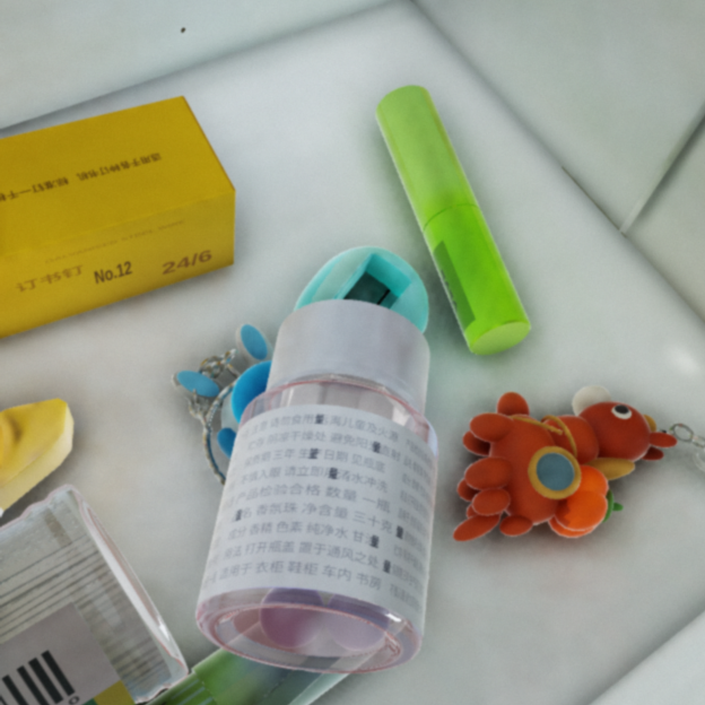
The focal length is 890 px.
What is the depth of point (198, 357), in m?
0.21
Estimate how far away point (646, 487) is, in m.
0.23
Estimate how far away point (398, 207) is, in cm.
24.5
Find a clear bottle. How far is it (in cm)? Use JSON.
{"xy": [309, 467], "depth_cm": 14.8}
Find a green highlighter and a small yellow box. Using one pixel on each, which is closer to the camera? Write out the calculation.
Green highlighter: pixel (438, 202), depth: about 22.9 cm
Small yellow box: pixel (75, 223), depth: about 18.7 cm
Depths: 18.7 < 22.9
Closer: small yellow box
